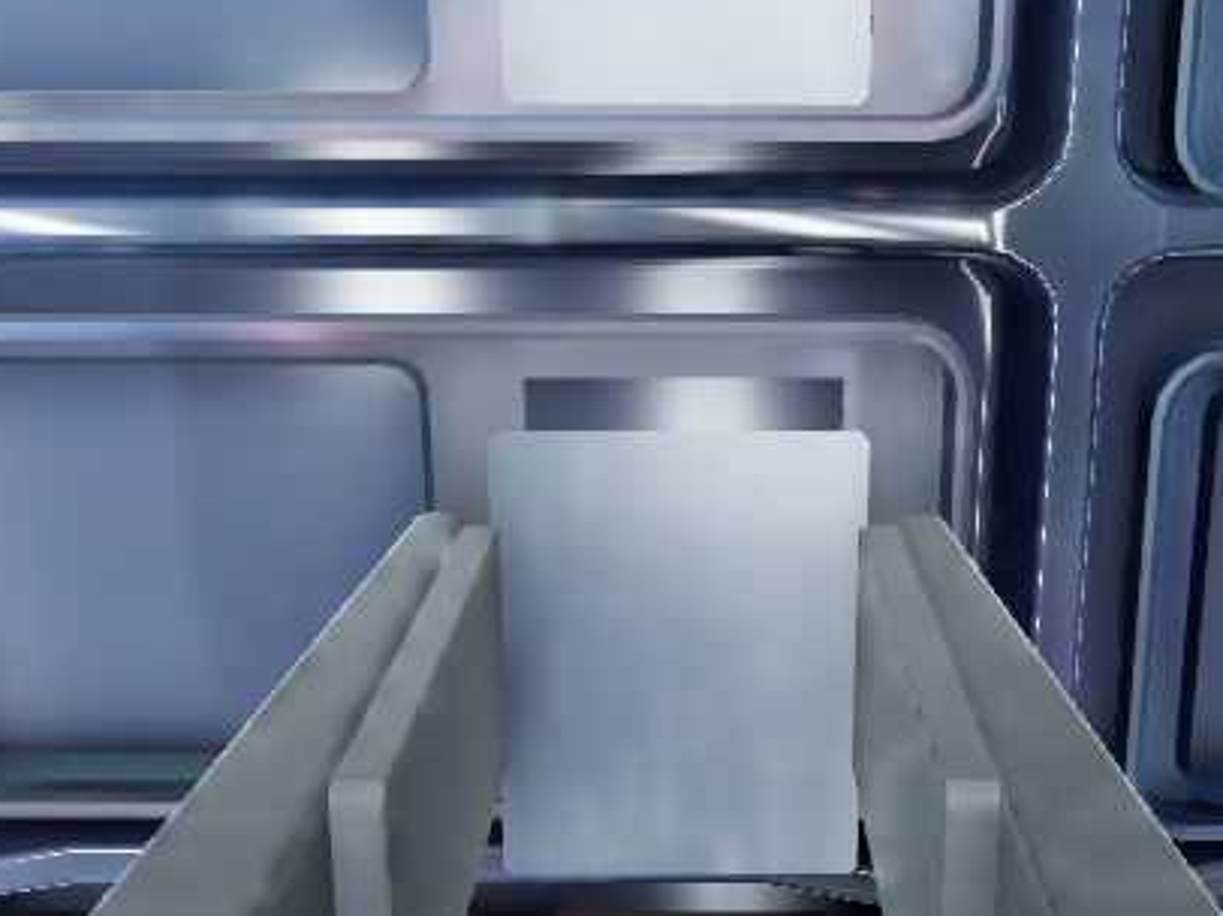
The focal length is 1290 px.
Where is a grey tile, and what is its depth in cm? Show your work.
Pixel: (619, 682)
Edge pixels: (503, 652), (854, 652)
Span in the image = 854 - 503 = 351 px
True span ~ 3.0 cm
Distance = focal length * true span / span in the image = 1290 * 3.0 / 351 = 11.0 cm
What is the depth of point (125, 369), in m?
0.121
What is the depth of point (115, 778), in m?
0.124
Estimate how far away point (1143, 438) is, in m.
0.118
